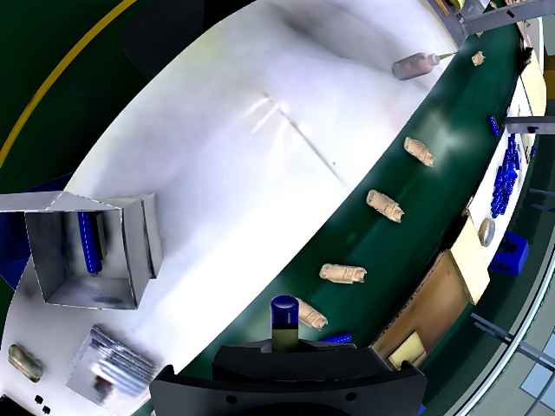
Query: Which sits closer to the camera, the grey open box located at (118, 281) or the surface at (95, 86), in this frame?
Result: grey open box located at (118, 281)
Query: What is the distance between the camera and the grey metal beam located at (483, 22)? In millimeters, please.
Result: 331
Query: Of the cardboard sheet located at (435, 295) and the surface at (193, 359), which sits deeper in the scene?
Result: cardboard sheet located at (435, 295)
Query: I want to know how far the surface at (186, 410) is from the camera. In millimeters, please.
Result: 62
